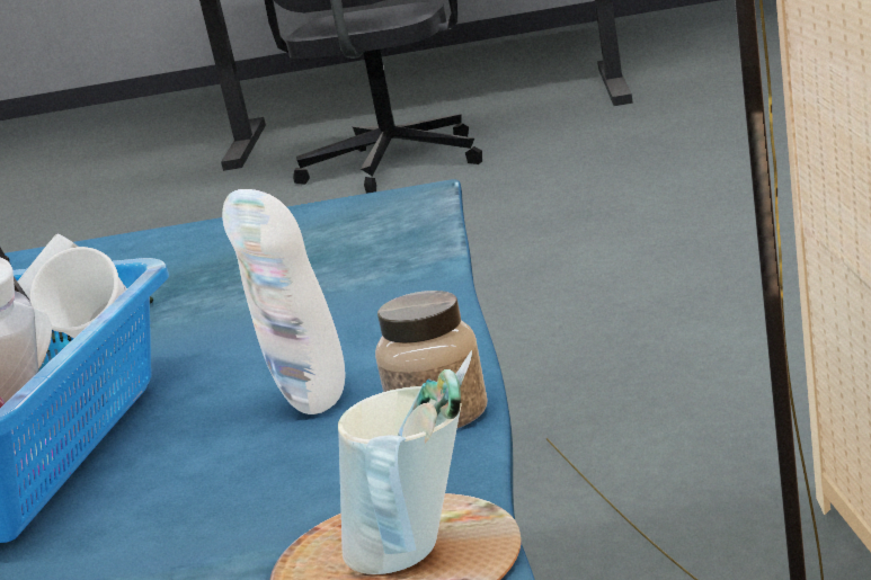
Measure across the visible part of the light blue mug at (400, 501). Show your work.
True span ≈ 11.6 cm
Edges: (397, 388), (403, 569)
Span in pixels = √((403 − 397)² + (569 − 388)²) = 181 px
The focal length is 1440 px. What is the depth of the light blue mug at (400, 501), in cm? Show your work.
Distance = focal length × true span / span in pixels = 1440 × 11.6 / 181 = 92.3 cm
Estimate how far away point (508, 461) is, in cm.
105.1
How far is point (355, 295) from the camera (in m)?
1.432
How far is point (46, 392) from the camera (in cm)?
103.4
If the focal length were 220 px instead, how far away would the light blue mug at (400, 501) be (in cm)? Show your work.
Distance = focal length × true span / span in pixels = 220 × 11.6 / 181 = 14.1 cm
